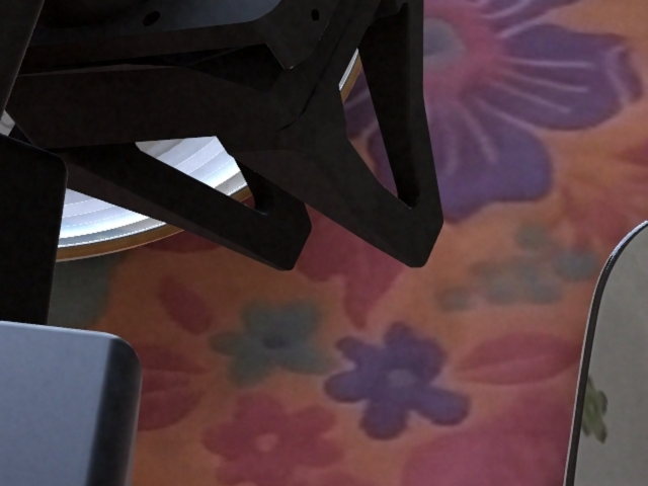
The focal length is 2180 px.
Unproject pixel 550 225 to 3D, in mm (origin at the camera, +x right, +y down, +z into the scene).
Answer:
(62, -5, 596)

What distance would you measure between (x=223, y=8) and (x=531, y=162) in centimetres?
21.8

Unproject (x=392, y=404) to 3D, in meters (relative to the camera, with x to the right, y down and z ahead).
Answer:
(0.018, 0.041, 0.557)

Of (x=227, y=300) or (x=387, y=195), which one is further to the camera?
(x=227, y=300)

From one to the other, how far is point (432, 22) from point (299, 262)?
3.72 inches

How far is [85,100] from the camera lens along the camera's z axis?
0.44 m

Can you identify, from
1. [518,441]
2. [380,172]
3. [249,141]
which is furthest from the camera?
[380,172]

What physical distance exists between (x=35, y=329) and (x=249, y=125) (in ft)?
0.73

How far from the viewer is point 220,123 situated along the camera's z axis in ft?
1.40

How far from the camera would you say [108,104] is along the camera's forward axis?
43.8cm

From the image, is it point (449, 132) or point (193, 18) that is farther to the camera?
point (449, 132)

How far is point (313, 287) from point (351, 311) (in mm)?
12

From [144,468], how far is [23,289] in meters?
0.16

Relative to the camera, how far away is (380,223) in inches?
18.33

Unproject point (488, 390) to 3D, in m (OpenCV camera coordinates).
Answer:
(0.042, 0.038, 0.562)

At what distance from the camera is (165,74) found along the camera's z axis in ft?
1.40

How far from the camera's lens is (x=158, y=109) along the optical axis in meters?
0.43

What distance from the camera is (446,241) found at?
23.09 inches

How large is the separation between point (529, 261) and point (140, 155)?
153mm

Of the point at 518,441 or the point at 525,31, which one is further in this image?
the point at 525,31

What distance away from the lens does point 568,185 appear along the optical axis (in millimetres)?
604

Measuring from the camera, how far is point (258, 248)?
50.0 centimetres

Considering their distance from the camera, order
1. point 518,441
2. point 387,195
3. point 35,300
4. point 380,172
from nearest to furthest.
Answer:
1. point 35,300
2. point 387,195
3. point 518,441
4. point 380,172
